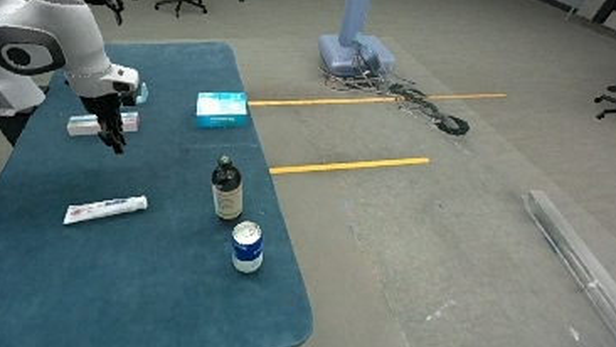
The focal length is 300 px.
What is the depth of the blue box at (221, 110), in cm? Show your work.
Real size ~ 16.1 cm
Endpoints: (196, 110), (245, 110)
Size in the image = 245 - 196 = 49 px
Depth = focal length * real size / size in the image = 300 * 16.1 / 49 = 98.6 cm
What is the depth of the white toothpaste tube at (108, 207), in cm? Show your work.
Real size ~ 16.2 cm
Endpoints: (66, 215), (134, 203)
Size in the image = sqrt((134 - 66)**2 + (215 - 203)**2) = 69 px
Depth = focal length * real size / size in the image = 300 * 16.2 / 69 = 70.4 cm
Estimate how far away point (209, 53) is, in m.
1.415
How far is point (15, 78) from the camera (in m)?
0.955
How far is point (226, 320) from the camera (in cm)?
60.5
